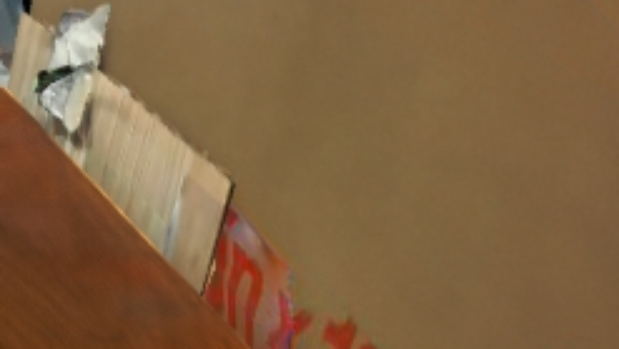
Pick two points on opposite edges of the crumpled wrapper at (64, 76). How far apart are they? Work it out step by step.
Real span ≈ 4.9 cm
Edge pixels: (54, 115), (83, 12)
Span in the image = √((83 - 54)² + (115 - 12)²) = 107 px
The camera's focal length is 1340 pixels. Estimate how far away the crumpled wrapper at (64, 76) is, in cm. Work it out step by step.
Distance = focal length · real span / span in the image = 1340 · 4.9 / 107 = 61.4 cm
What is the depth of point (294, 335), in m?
0.453
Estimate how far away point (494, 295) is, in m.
0.372
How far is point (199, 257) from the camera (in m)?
0.507
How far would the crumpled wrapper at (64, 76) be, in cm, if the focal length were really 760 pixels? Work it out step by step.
Distance = focal length · real span / span in the image = 760 · 4.9 / 107 = 34.8 cm
